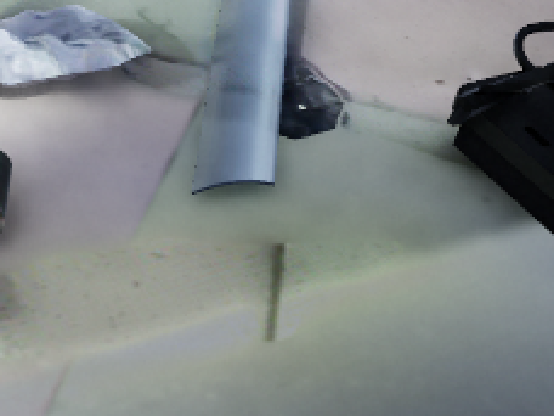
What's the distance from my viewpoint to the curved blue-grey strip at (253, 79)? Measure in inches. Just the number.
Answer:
21.2
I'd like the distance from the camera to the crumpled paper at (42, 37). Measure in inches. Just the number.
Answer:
19.9
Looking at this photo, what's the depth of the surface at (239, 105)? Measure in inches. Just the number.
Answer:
20.4
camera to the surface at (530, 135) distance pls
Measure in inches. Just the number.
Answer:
20.6
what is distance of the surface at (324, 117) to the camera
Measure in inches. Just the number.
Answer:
21.1
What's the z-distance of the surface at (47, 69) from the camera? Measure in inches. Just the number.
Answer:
19.6
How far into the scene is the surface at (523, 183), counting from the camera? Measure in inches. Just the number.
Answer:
20.3
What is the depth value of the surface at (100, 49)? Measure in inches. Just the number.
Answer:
20.0
